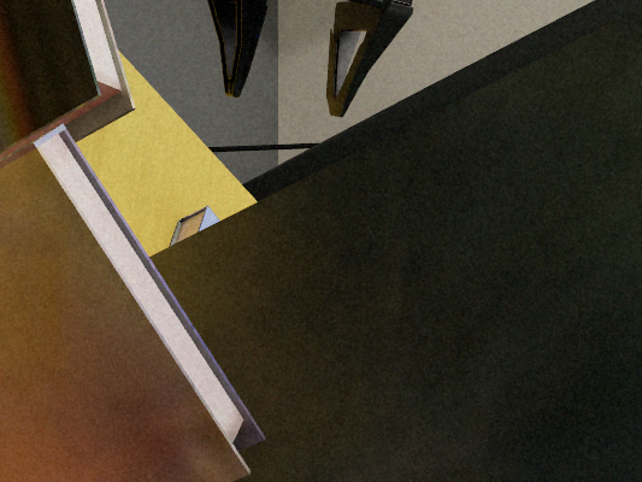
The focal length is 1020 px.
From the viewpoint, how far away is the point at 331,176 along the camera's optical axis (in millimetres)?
570

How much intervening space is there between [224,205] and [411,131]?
1.737 ft

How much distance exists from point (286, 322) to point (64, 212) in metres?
0.164

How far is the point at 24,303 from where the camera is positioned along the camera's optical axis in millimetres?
404

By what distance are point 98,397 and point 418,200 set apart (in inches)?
7.65

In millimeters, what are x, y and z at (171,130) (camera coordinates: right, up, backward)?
(-151, 111, -1027)

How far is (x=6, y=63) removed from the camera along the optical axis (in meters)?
0.462

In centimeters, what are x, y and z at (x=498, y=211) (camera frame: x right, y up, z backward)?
(8.4, 1.4, -48.3)

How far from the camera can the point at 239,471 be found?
414mm

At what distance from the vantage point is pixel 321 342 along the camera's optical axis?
1.625 ft

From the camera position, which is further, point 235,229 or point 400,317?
point 235,229

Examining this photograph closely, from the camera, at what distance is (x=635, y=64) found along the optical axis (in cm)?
49.1

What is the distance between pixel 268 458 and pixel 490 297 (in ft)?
0.414

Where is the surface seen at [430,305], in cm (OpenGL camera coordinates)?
(5.1, -3.0, -47.0)

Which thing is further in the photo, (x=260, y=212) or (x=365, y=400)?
(x=260, y=212)

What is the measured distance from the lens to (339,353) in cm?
48.4

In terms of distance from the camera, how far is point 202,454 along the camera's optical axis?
414 millimetres

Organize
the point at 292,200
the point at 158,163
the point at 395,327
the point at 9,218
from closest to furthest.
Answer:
the point at 9,218
the point at 395,327
the point at 292,200
the point at 158,163

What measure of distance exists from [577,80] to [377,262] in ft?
0.441

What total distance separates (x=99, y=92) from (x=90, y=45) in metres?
0.030

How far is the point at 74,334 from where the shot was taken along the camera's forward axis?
40.5 cm

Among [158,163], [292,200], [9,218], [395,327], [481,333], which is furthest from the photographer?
[158,163]

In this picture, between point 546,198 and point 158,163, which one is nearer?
point 546,198
